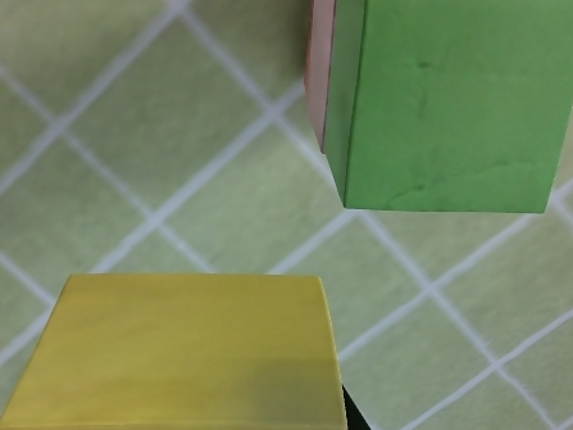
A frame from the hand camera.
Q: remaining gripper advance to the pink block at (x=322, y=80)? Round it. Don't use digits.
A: Eight centimetres
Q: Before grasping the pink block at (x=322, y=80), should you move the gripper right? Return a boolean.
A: True
